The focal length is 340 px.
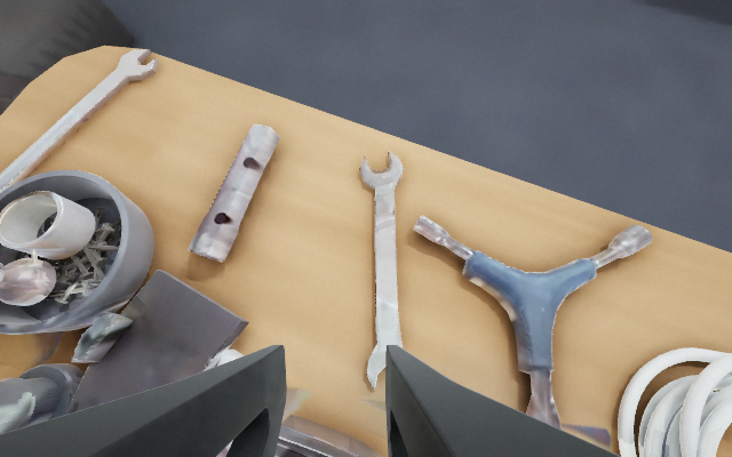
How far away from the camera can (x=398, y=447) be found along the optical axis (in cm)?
6.5

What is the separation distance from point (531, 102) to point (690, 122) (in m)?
0.219

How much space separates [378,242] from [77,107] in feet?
0.640

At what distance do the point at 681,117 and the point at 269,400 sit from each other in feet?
2.127

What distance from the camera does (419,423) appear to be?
0.129ft

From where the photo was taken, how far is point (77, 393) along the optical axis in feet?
0.486

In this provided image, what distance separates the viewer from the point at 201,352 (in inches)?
6.03

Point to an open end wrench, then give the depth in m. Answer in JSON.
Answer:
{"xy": [61, 128], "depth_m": 0.198}

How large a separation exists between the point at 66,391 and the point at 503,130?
0.503 metres

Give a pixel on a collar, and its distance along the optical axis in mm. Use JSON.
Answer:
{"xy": [25, 211], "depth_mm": 160}

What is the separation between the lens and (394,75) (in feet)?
1.665

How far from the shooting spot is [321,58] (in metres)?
0.519

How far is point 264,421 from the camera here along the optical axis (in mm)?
68

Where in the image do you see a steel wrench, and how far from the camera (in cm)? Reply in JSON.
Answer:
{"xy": [384, 210], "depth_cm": 18.1}

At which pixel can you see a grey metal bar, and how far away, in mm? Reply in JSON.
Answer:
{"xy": [243, 175], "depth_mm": 173}

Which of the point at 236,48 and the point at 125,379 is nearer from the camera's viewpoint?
the point at 125,379

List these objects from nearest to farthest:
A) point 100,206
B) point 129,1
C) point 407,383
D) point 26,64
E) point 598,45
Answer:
point 407,383
point 100,206
point 26,64
point 598,45
point 129,1

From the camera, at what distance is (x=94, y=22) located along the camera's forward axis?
459mm

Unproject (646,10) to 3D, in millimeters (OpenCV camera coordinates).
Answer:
(446, -346, 544)

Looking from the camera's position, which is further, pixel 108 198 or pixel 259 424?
pixel 108 198

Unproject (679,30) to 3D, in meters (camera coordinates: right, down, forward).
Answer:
(0.487, -0.308, 0.531)
